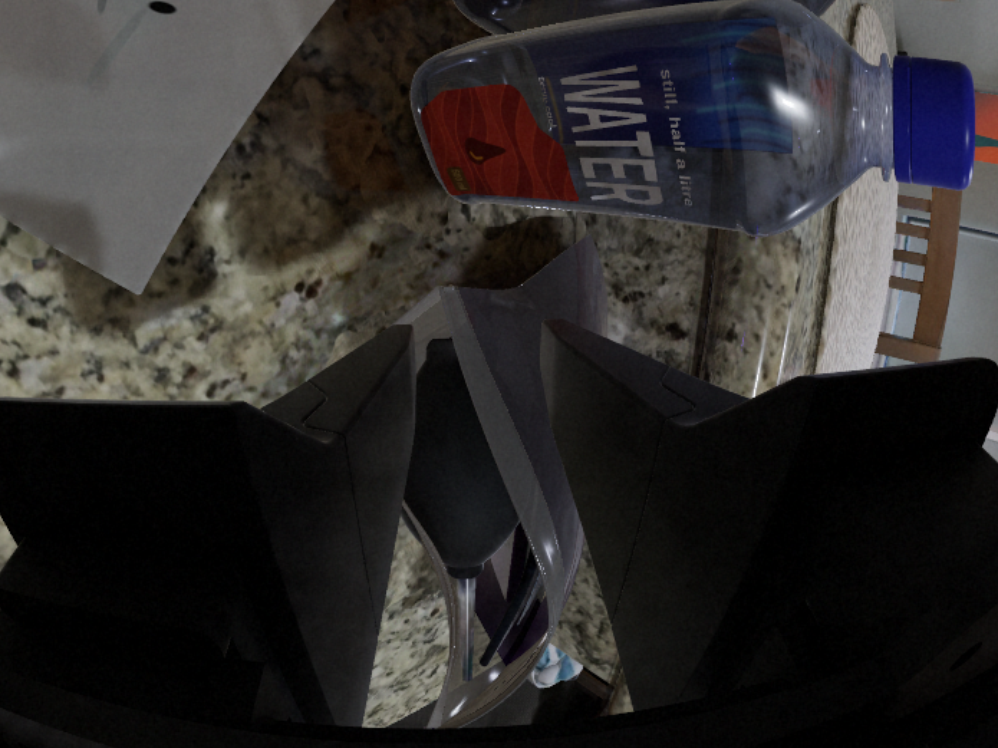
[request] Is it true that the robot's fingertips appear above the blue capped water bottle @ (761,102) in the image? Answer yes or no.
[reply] No.
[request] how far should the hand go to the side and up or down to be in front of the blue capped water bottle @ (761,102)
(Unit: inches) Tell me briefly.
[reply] Just 2.4 inches right and 2.1 inches up.
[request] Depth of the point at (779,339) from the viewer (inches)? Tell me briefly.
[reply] Estimated at 7.5 inches.
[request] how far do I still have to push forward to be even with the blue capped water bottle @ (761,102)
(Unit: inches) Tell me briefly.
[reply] Approx. 0.5 inches.
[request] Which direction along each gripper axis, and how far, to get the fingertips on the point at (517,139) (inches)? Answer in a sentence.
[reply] It needs 0.6 inches right, 1.4 inches up and 2.9 inches forward.
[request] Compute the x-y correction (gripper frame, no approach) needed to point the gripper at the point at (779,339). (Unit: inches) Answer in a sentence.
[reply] Aligning the claw with the point at (779,339) in the gripper's frame takes 5.1 inches right and 1.3 inches down.
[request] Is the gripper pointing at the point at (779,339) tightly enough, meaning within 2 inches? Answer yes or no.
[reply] No.
